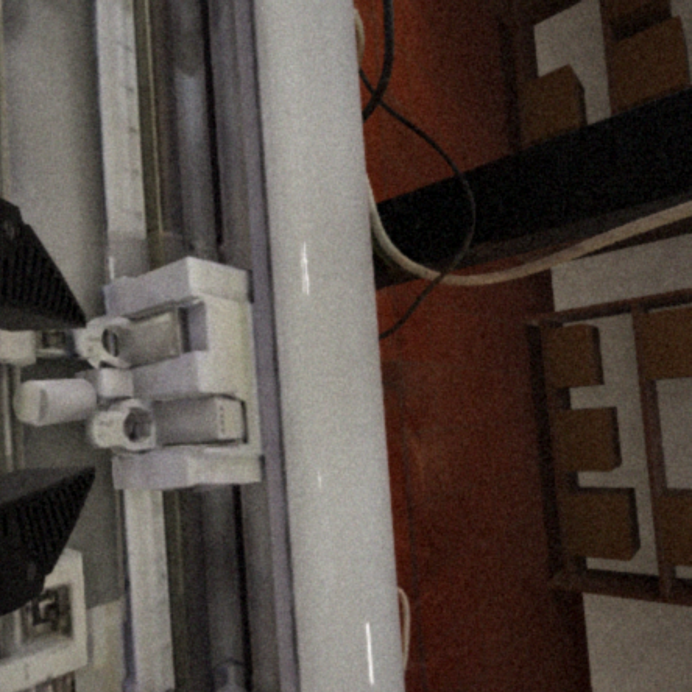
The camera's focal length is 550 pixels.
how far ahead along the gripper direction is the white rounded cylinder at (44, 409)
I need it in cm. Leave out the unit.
2.0
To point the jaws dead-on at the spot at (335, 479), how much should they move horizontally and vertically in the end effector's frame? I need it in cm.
right by 10.3 / down by 3.6
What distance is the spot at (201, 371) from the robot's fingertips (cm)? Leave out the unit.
5.8
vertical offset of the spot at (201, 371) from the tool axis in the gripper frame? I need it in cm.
up by 1.0
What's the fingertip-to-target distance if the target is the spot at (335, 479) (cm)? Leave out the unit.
11.6
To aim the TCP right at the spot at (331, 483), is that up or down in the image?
down
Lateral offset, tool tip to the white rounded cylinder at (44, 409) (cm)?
left by 1.4
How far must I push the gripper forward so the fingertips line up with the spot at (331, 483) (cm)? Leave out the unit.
3.6
